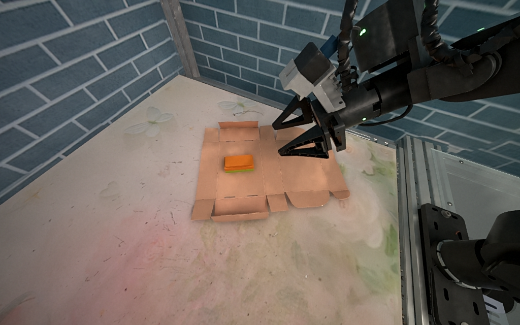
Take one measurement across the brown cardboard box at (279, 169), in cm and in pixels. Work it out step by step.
Physical span ≈ 31.9 cm
Edge pixels: (199, 172), (339, 168)
Span in the image = √((339 − 199)² + (172 − 168)²) = 140 px
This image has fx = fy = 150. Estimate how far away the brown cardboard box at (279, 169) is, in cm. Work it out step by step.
Distance = focal length × physical span / span in the image = 150 × 31.9 / 140 = 34.2 cm
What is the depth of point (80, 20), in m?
0.292
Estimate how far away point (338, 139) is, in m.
0.237
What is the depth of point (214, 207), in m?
0.301
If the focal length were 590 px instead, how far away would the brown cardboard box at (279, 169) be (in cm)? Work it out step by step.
Distance = focal length × physical span / span in the image = 590 × 31.9 / 140 = 134.4 cm
